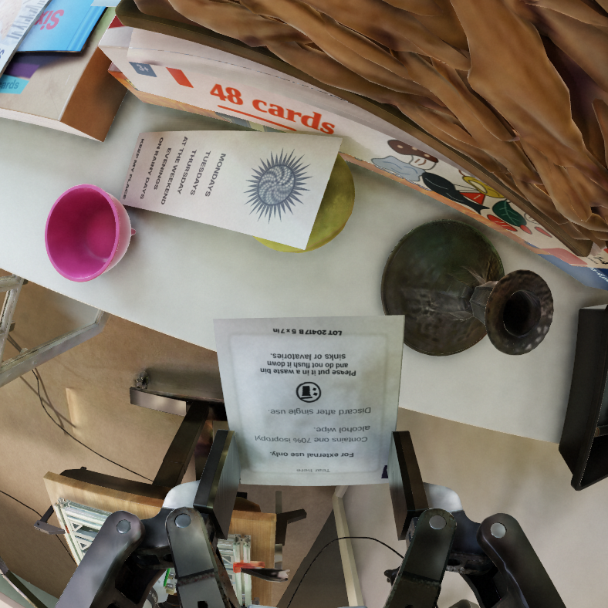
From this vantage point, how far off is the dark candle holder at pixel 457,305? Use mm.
Around 189 millimeters.

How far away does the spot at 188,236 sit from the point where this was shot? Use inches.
Around 8.5 inches.

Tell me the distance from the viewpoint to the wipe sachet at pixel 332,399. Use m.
Around 0.119 meters.

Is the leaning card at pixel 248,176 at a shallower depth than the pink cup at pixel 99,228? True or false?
True.

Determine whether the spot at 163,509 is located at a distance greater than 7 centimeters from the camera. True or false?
True.

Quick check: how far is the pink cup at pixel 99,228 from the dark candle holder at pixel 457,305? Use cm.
Around 23.6 centimeters.

